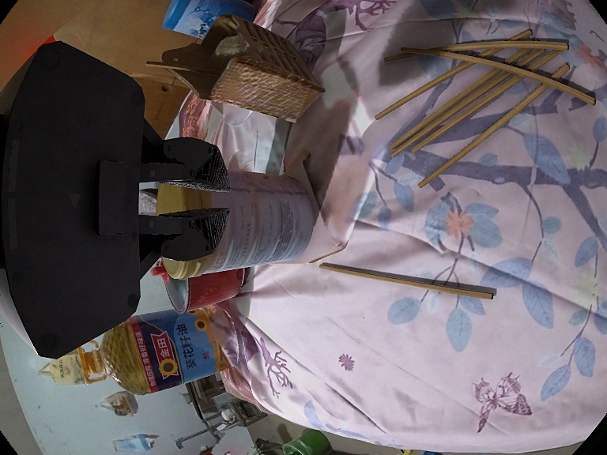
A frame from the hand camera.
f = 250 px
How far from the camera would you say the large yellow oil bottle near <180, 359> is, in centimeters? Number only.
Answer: 38.7
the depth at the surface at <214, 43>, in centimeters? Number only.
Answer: 28.7
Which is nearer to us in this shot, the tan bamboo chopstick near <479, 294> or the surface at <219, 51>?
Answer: tan bamboo chopstick near <479, 294>
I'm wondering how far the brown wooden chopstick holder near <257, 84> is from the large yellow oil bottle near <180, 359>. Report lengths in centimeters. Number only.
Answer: 46.7
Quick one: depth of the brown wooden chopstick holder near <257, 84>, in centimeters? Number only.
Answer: 25.7
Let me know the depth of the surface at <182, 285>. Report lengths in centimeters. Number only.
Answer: 36.1
